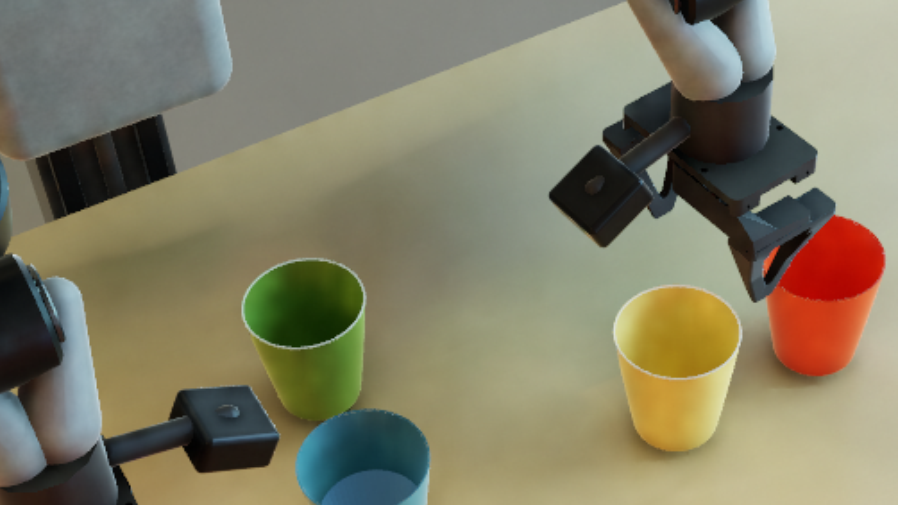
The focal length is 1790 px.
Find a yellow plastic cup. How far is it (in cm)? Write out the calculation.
Position in the image: (673, 387)
Edge pixels: (677, 284), (677, 451)
Size in pixels = 451 - 284 = 167 px
Physical size: about 10.5 cm
Depth = focal length * physical size / size in pixels = 1790 * 10.5 / 167 = 112.5 cm
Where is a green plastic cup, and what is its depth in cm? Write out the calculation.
Position in the image: (301, 333)
Edge pixels: (303, 258), (303, 419)
Size in pixels = 419 - 258 = 161 px
Physical size: about 10.4 cm
Depth = focal length * physical size / size in pixels = 1790 * 10.4 / 161 = 115.6 cm
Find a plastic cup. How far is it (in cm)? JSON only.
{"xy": [337, 462], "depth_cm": 107.6}
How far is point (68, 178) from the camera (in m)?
1.35
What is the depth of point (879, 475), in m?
1.11
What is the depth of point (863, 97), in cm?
136.1
